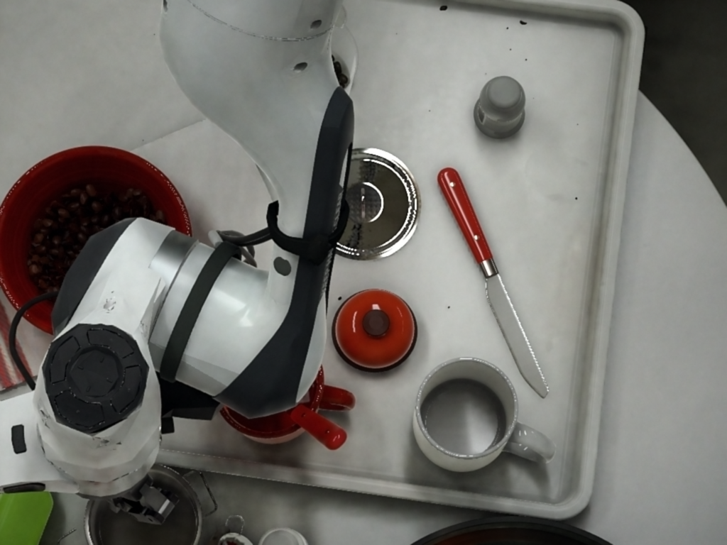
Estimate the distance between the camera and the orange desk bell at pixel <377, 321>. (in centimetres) 177
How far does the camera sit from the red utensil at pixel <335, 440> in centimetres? 164
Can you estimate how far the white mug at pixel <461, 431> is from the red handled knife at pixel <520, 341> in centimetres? 9
